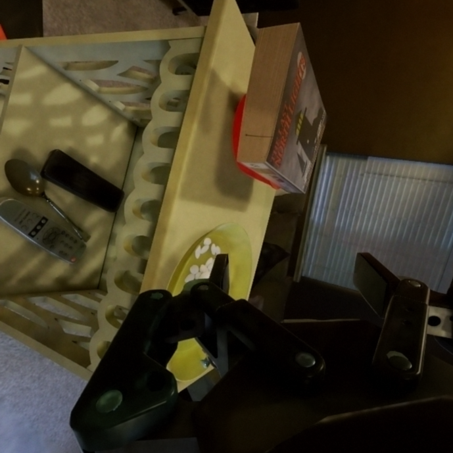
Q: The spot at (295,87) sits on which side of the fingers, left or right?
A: right
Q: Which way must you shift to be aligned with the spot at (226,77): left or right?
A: left
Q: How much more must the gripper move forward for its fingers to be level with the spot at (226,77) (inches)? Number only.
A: 6.2
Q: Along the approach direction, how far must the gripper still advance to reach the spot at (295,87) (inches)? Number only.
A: 4.4
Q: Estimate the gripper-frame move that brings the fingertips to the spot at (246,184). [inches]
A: left 0.9, up 0.6 and forward 8.6
